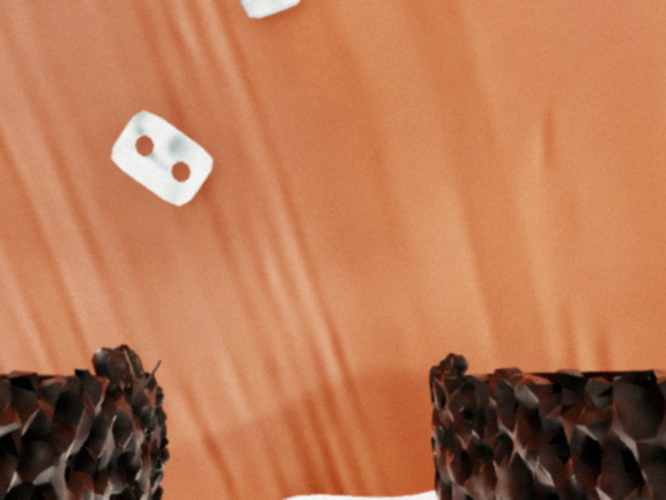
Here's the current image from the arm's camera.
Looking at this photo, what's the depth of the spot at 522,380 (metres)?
0.052 metres
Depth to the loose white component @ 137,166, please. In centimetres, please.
11.9 centimetres
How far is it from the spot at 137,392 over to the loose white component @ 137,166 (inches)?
2.4 inches
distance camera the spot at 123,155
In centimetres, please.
11.9 centimetres
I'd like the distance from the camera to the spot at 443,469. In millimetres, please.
74 millimetres
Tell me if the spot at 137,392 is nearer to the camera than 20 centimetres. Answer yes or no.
yes
